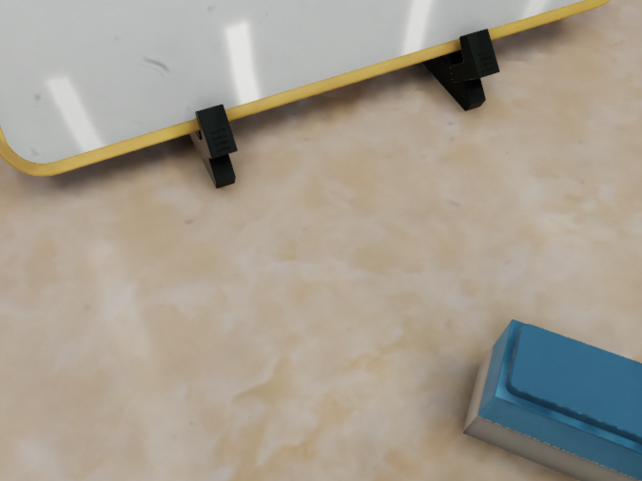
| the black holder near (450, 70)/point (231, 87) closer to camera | point (231, 87) |
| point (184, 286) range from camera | 27.0 centimetres |
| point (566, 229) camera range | 30.8 centimetres |
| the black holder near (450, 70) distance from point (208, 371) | 21.4 centimetres |
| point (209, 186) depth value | 30.5 centimetres |
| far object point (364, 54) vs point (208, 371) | point (364, 54) |
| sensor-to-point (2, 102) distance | 25.7 centimetres |
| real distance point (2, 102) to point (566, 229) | 26.8 centimetres |
